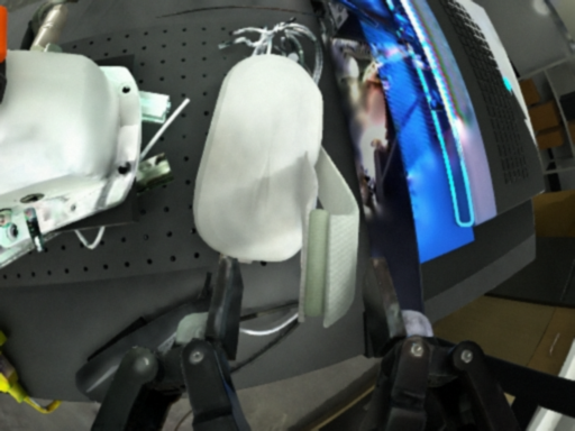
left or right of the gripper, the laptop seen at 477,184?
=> right
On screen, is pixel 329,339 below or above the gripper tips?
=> below
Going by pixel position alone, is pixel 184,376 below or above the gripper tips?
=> below
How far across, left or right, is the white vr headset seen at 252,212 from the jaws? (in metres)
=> 0.03 left
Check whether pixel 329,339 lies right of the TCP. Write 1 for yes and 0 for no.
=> 1
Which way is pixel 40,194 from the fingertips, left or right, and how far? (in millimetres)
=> 198 left
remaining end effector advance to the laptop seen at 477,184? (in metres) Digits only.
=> 0.14
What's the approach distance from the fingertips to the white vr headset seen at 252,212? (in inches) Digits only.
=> 3
